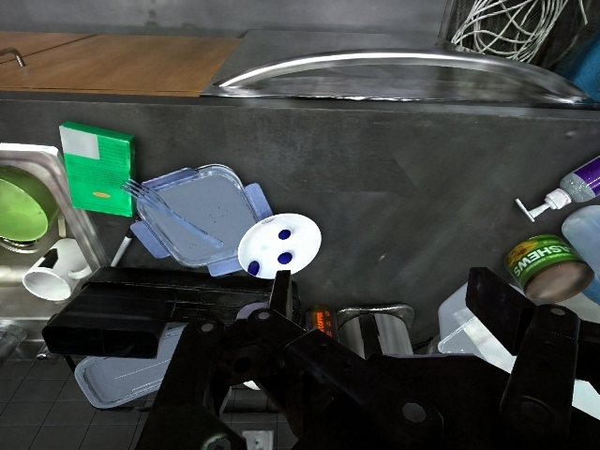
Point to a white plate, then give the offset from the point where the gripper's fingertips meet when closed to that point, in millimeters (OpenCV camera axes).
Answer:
[282,252], offset (-68, 22, 380)

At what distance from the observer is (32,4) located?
1044 millimetres

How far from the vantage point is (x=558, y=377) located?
0.248ft

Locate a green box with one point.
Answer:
(89, 188)

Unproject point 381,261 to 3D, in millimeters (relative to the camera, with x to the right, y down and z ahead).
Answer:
(150, 67, 593)

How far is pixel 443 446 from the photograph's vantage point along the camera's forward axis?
6.7cm

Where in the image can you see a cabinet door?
(142, 65)

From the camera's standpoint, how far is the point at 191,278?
1.861 feet

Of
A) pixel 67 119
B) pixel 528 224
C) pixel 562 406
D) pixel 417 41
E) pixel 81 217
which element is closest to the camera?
pixel 562 406

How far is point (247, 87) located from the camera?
0.471 metres

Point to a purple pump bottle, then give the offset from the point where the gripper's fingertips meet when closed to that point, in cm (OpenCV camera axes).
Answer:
(572, 187), offset (35.5, -8.1, 29.4)

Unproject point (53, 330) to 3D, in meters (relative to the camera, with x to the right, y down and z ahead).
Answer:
(-0.359, 0.154, 0.467)

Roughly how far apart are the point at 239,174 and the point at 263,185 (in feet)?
0.129

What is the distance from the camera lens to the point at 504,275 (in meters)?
0.625

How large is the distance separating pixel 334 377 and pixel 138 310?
0.495 m

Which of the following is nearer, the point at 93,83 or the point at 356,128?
the point at 356,128

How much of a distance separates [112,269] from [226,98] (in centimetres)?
35.9

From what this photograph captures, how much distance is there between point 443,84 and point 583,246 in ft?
1.096

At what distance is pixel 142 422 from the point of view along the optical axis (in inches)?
26.47

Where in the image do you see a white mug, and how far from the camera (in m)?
(59,258), 0.653 m

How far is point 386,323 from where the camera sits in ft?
2.092

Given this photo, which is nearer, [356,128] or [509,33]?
[356,128]
